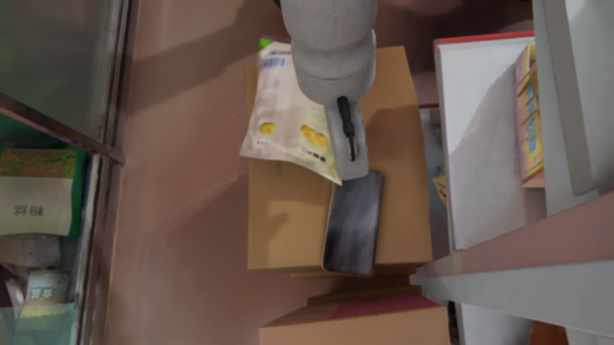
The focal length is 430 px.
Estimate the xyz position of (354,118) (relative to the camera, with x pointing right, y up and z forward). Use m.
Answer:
(0.051, 0.058, 0.456)

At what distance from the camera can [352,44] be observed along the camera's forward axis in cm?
38.7

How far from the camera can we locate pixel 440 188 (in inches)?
28.57

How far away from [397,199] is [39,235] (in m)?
0.91

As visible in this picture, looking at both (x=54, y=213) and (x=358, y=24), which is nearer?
(x=358, y=24)

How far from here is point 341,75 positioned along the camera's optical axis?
1.376ft

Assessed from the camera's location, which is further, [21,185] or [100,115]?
[100,115]

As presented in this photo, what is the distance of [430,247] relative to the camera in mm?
639

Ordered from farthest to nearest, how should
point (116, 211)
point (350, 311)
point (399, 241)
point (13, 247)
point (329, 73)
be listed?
point (116, 211) → point (13, 247) → point (399, 241) → point (350, 311) → point (329, 73)

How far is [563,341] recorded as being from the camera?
1.116 feet

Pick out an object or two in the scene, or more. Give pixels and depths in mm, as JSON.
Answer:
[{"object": "phone", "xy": [344, 251], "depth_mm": 652}]

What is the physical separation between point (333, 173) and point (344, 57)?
0.27 meters

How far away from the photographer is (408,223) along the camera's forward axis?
655mm

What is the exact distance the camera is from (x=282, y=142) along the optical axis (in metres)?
0.65

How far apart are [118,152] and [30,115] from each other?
322mm

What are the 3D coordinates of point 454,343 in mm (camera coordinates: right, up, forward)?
(269, -311, 781)

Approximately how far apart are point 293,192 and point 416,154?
20.8 cm

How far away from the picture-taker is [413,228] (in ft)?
2.14
